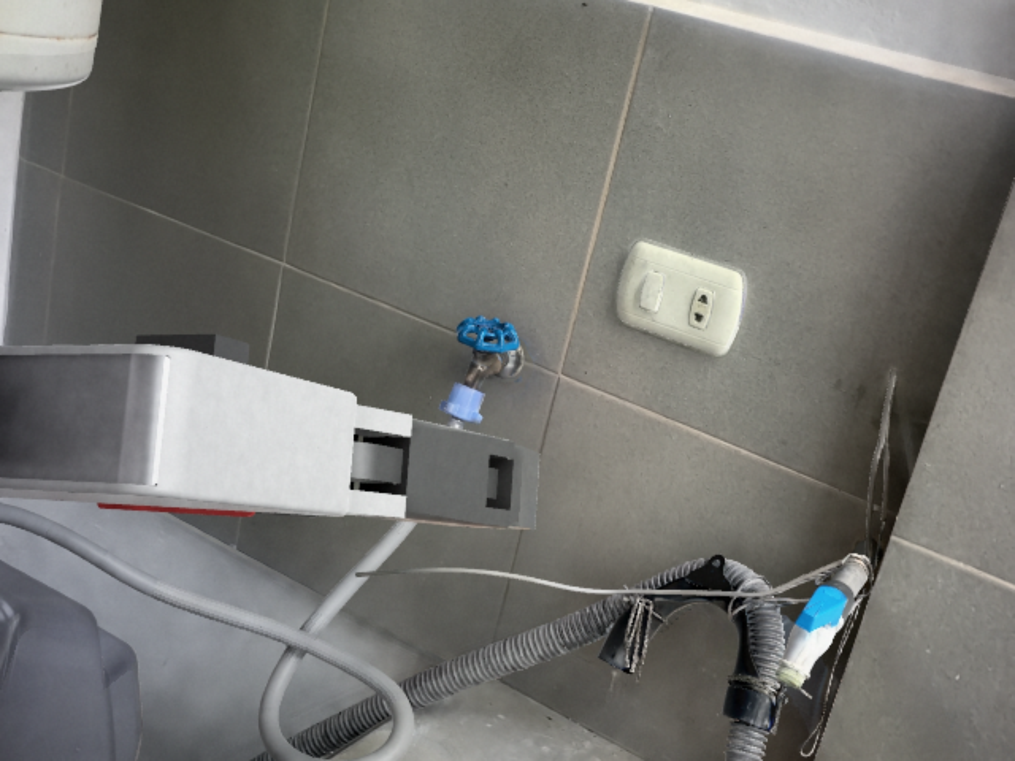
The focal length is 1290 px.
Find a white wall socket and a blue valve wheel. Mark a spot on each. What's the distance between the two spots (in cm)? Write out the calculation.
White wall socket: pixel (689, 297), depth ≈ 113.5 cm
Blue valve wheel: pixel (465, 328), depth ≈ 117.9 cm
Gap across the image ≈ 20.0 cm
Depth gap = 117.9 - 113.5 = 4.4 cm
Straight-line distance = √(gap across the image² + depth gap²) = √(20.0² + 4.4²) = 20.5 cm
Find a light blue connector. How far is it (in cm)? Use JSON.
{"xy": [462, 397], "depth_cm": 119.1}
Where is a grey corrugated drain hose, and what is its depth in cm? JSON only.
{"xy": [757, 655], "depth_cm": 105.0}
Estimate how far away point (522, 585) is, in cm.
129.1
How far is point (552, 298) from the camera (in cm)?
121.7
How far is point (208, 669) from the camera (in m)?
1.569
